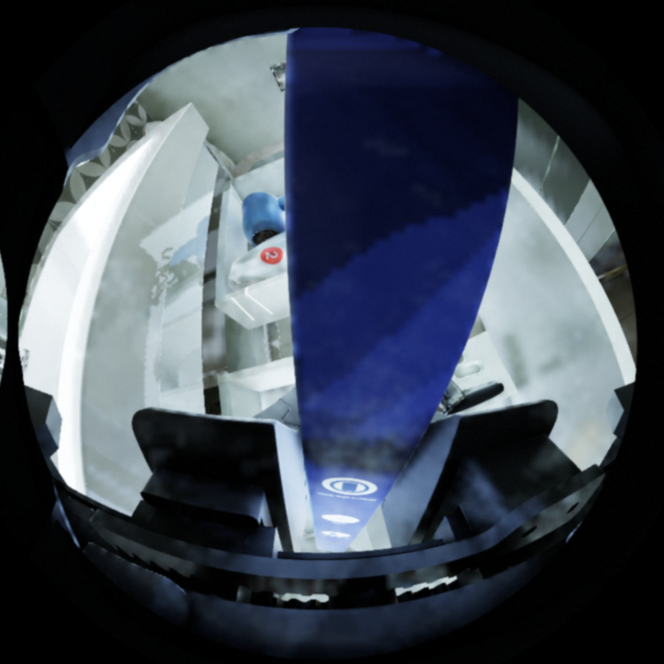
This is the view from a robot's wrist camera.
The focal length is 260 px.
When you look at this photo, can you tell me which of the two, the toothbrush box at pixel [366, 369] or pixel [114, 305], is positioned farther away from the camera that took it?
[A] the toothbrush box at pixel [366, 369] [B] pixel [114, 305]
Answer: B
What's the depth to pixel [233, 237]?
[A] 0.090 meters [B] 0.402 meters [C] 0.148 meters [D] 0.244 meters
Answer: B
Would you say pixel [346, 495] is behind pixel [161, 427], depth-wise, from the camera's view?
[A] No [B] Yes
Answer: B
Depth of pixel [541, 361] from the viewer?
[A] 0.705 meters [B] 0.365 meters [C] 0.189 meters
Answer: C
Depth estimate for pixel [328, 122], please.
Answer: 0.020 meters
Can you estimate how far the toothbrush box at pixel [366, 369] is from pixel [233, 237]?
[A] 0.436 meters [B] 0.794 meters
Answer: A
Pixel [328, 122] and pixel [161, 427]: distance?
[A] 0.050 meters [B] 0.070 meters
Answer: A
